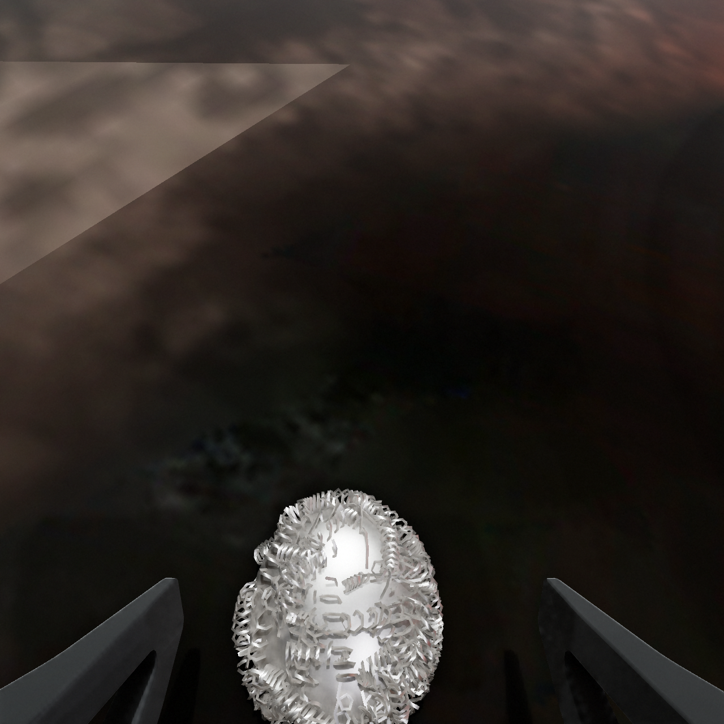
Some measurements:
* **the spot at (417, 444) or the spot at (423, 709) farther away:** spot at (417, 444)
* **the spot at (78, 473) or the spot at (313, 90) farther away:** spot at (313, 90)
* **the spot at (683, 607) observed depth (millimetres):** 145
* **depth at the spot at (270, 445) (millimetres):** 164
